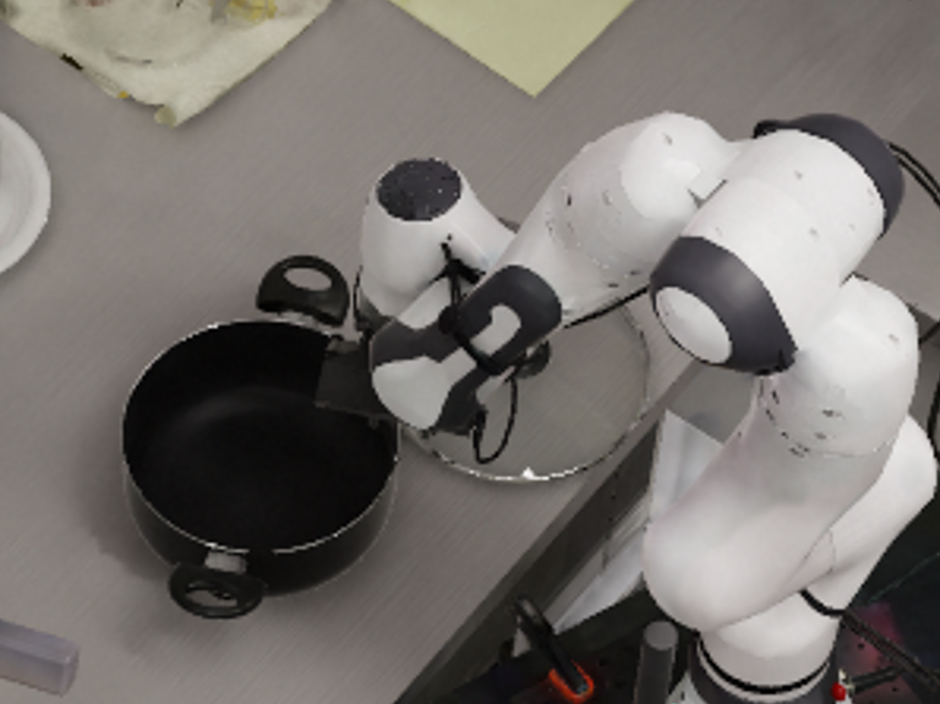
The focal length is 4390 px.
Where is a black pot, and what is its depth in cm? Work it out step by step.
Location: (219, 446)
Endpoints: (211, 325), (311, 589)
Apparent size = sqrt((311 - 211)**2 + (589 - 325)**2) = 282 px
True size ~ 25.8 cm
Depth = focal length * true size / apparent size = 4390 * 25.8 / 282 = 401.6 cm
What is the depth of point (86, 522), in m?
3.858
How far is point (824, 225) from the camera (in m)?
3.123
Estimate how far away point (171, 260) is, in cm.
402.4
